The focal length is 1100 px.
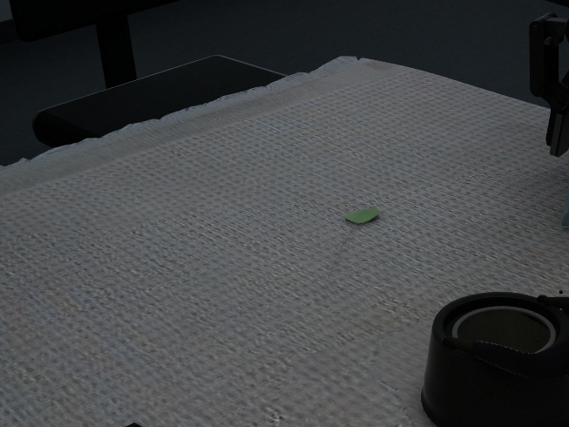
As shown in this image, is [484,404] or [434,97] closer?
[484,404]

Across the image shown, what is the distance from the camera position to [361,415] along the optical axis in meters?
0.653

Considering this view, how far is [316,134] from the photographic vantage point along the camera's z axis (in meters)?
1.067

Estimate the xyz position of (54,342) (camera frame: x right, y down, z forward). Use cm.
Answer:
(-15.9, 8.9, 75.8)

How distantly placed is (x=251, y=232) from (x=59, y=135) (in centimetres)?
114.5

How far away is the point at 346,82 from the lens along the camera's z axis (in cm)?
119.8

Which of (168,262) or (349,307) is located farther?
(168,262)

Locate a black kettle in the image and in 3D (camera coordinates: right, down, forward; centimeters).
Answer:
(541, 401), at (14.2, 10.4, 60.3)

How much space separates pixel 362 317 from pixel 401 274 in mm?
65

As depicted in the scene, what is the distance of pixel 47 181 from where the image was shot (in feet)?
3.337

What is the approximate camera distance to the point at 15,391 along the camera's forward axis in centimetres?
70.6

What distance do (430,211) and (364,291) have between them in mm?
138

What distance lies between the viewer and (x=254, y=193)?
958 millimetres

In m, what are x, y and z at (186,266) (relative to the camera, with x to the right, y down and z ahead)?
(-0.076, 0.041, 0.847)

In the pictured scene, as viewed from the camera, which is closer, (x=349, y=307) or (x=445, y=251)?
(x=349, y=307)

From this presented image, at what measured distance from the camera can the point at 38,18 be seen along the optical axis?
197.9cm

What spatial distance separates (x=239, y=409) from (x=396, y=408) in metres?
0.096

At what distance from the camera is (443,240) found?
849 millimetres
